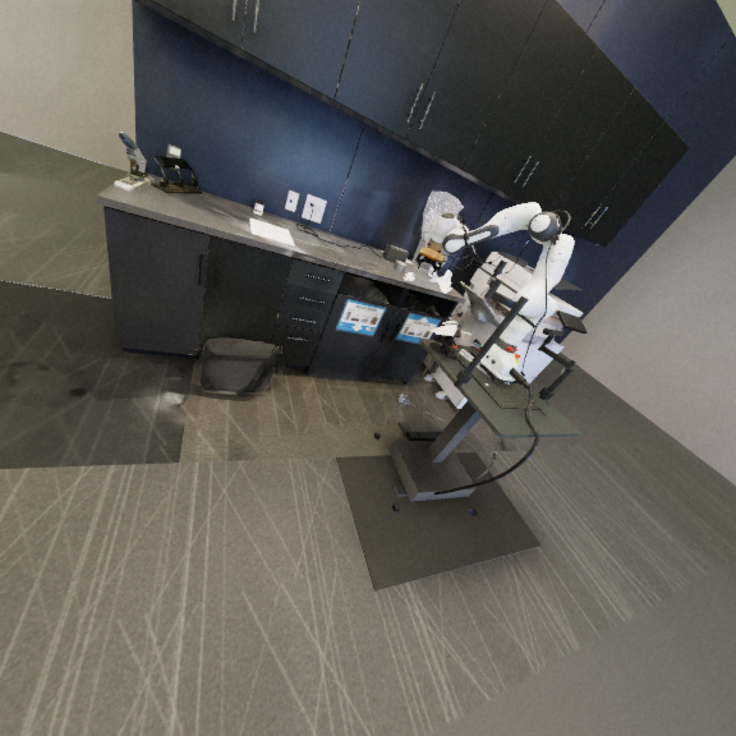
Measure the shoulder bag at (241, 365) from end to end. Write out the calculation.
True size ≈ 45.9 cm
Opposite edges: (202, 363), (283, 368)
Size in pixels = √((283 - 202)² + (368 - 363)²) = 81 px
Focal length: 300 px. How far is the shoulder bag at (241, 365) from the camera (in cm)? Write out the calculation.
Depth = focal length × true size / size in pixels = 300 × 45.9 / 81 = 170.0 cm
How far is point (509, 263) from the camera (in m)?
2.183
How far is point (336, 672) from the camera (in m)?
1.001
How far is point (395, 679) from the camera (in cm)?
104.3
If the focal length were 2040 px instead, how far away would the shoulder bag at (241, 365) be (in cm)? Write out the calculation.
Depth = focal length × true size / size in pixels = 2040 × 45.9 / 81 = 1156.0 cm
